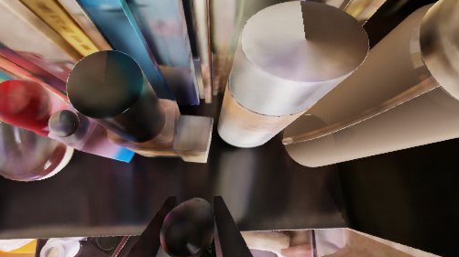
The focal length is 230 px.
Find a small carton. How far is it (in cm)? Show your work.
Position in the image: (196, 133)
Endpoints: (175, 135), (210, 141)
Apparent span = sqrt((210 - 175)^2 + (141 - 135)^2) = 36 px
Physical span ≈ 1.8 cm
Distance = focal length * physical span / apparent span = 230 * 1.8 / 36 = 11.5 cm
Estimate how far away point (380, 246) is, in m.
0.544
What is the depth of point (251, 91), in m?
0.083
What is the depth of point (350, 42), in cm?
7.1
